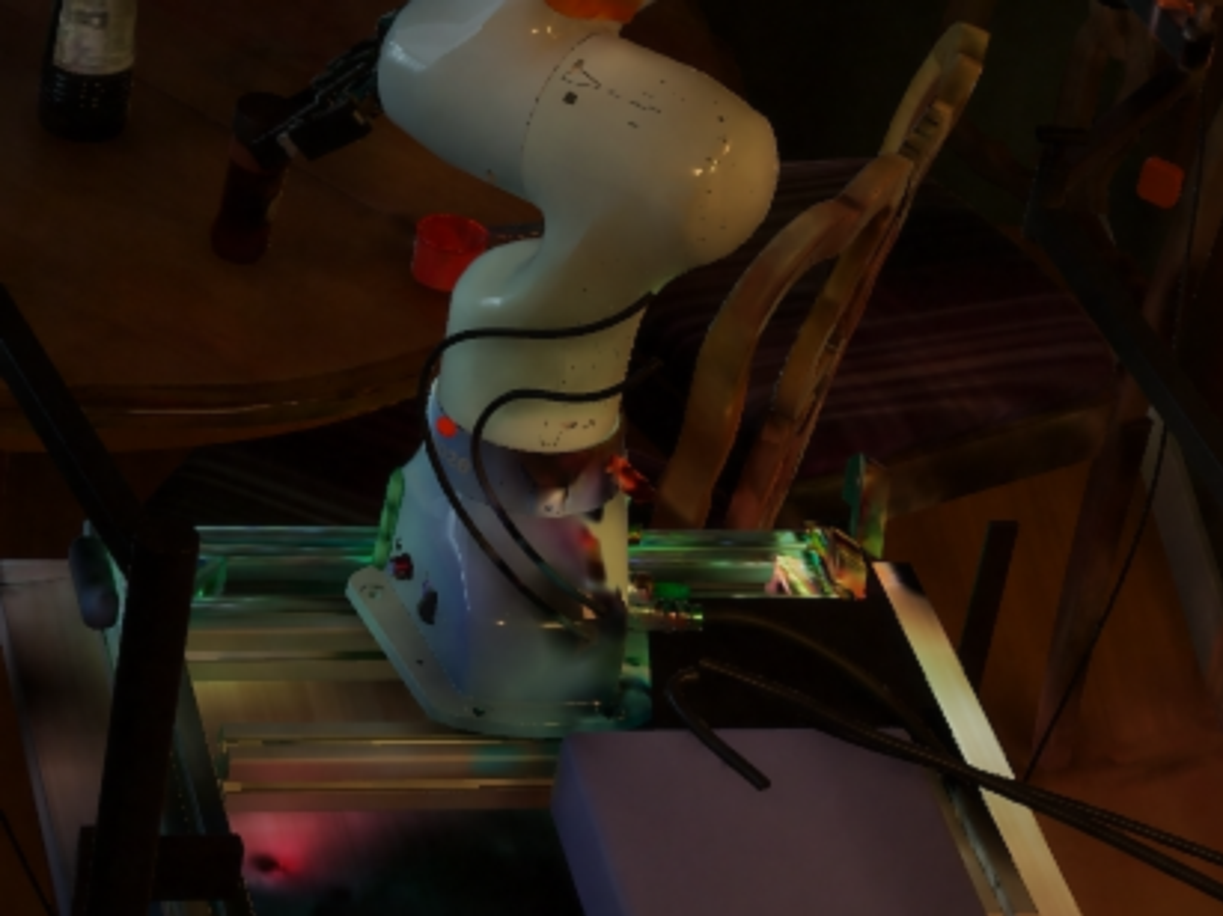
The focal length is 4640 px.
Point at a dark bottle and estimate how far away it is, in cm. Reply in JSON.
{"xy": [93, 105], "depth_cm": 337.1}
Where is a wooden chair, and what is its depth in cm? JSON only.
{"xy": [754, 504], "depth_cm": 347.3}
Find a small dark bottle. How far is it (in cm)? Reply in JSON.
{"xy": [239, 236], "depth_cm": 327.5}
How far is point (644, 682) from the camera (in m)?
2.831
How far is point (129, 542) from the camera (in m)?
2.255
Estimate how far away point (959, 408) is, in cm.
395.0
